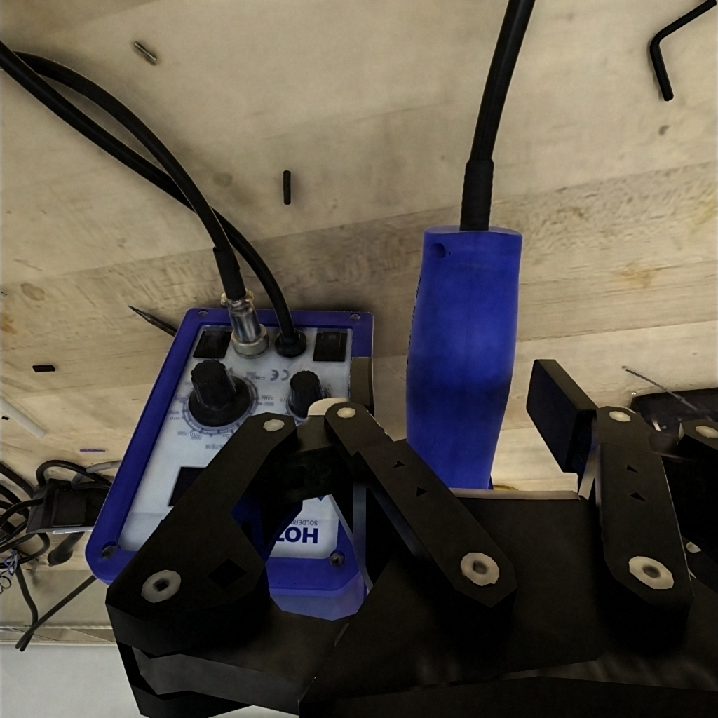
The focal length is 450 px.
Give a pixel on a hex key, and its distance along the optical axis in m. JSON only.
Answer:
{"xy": [655, 42], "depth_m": 0.146}

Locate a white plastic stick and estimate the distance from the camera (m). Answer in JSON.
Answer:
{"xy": [19, 414], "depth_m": 0.335}

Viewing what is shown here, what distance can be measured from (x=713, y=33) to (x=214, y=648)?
217 millimetres

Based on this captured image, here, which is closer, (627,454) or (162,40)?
(627,454)

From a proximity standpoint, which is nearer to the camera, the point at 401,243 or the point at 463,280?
the point at 463,280

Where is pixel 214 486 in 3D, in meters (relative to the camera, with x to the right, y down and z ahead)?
(-0.030, 0.026, 0.092)

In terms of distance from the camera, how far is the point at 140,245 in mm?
220

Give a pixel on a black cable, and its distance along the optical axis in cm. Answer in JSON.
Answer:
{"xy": [22, 78], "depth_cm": 14.8}

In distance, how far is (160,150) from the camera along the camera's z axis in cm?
16.1

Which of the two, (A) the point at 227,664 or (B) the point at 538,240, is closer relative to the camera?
(A) the point at 227,664

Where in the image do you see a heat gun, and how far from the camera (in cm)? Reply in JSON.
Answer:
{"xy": [458, 335], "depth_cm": 13.7}

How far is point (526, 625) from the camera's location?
0.219 feet

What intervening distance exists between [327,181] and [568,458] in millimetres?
140

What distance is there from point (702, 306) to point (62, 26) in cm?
30.0

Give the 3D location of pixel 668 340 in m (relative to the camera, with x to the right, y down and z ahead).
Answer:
(0.172, -0.010, 0.251)

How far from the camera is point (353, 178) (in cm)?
18.9

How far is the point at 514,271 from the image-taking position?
0.145 metres

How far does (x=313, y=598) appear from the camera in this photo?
0.525 ft

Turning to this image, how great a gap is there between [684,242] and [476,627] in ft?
0.689

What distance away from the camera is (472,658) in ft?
0.208

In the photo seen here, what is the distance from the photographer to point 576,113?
0.543ft
